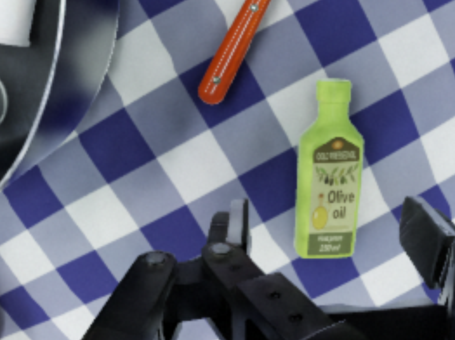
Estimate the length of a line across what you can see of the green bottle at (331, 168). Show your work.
Actual span ~ 4.2 cm
Edge pixels: (297, 167), (362, 170)
Span in the image = sqrt((362 - 297)**2 + (170 - 167)**2) = 65 px
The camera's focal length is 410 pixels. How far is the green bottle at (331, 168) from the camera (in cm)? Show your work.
Distance = focal length * actual span / span in the image = 410 * 4.2 / 65 = 26.5 cm
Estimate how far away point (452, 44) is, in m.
0.26
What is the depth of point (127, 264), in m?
0.30
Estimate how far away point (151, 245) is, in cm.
29.5
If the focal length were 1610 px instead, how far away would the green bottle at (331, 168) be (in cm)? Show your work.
Distance = focal length * actual span / span in the image = 1610 * 4.2 / 65 = 104.0 cm
